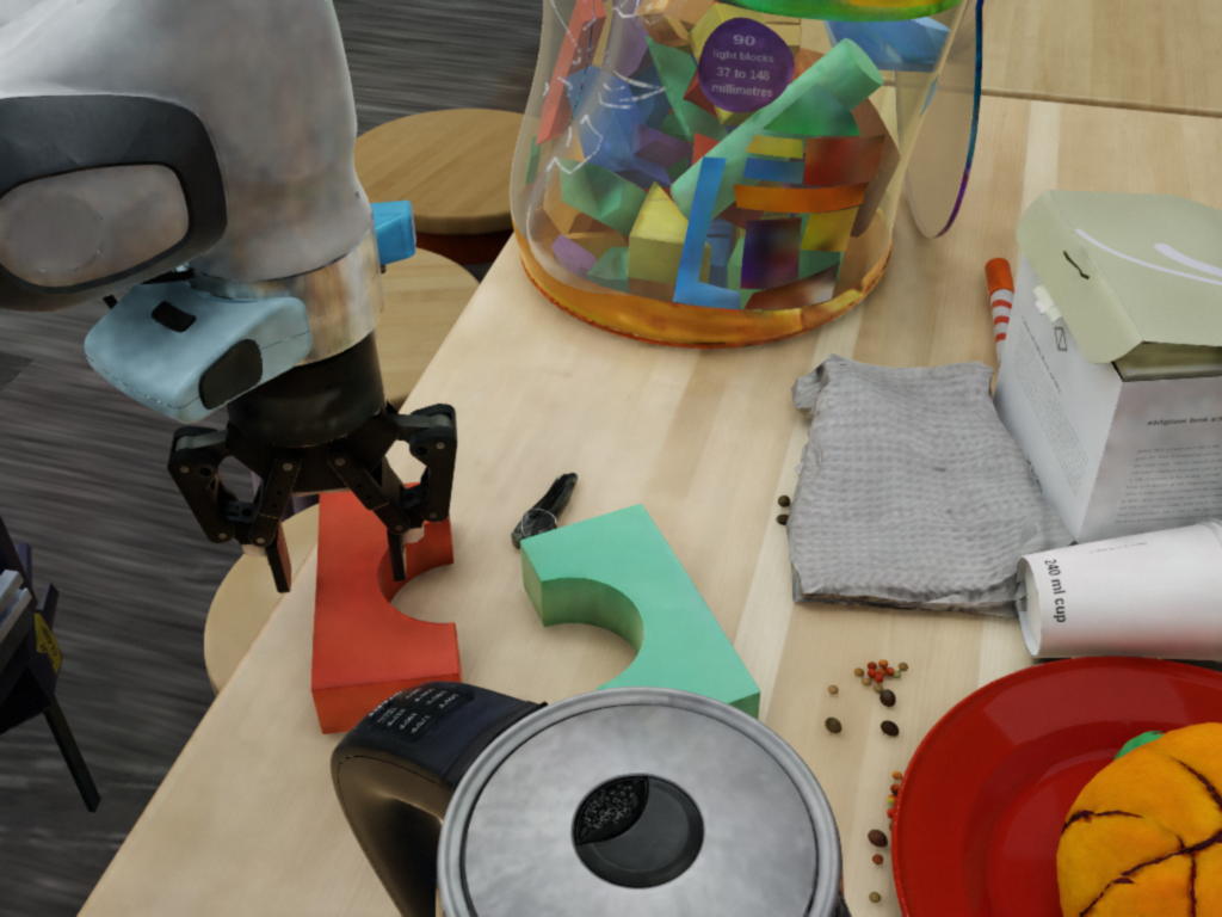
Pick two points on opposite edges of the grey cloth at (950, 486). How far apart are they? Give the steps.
Physical span ~ 13.9 cm
Edges: (798, 479), (1039, 491)
Span in pixels = sqrt((1039 - 798)**2 + (491 - 479)**2) = 241 px
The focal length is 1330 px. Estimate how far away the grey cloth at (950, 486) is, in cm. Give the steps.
Distance from the camera = focal length * physical span / span in pixels = 1330 * 13.9 / 241 = 76.7 cm
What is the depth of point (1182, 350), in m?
0.677
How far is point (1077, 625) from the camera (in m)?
0.681
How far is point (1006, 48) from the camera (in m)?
1.316
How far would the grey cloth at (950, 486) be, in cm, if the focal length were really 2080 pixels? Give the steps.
Distance from the camera = focal length * physical span / span in pixels = 2080 * 13.9 / 241 = 120.0 cm
